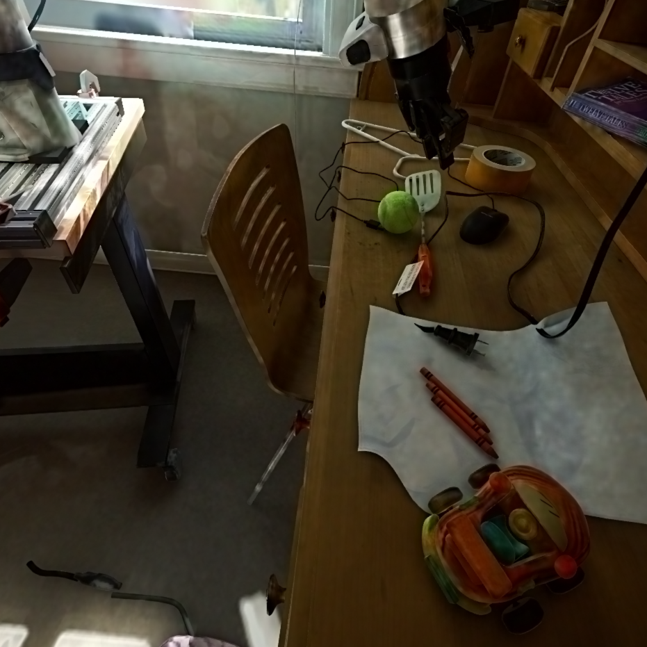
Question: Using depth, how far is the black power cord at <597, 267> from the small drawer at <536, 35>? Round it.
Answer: approx 65 centimetres

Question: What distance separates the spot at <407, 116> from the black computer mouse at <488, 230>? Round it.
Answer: Looks like 21 centimetres.

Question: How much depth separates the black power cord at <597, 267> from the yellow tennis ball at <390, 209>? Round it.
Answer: by 23 centimetres

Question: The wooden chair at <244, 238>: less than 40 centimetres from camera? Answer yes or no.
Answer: no

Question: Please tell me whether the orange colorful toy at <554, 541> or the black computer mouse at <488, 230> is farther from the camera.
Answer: The black computer mouse, I'd say.

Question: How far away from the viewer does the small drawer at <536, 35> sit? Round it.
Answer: It's about 73 centimetres away.

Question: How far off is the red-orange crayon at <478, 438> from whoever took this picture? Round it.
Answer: The camera is 36 centimetres from the red-orange crayon at <478, 438>.

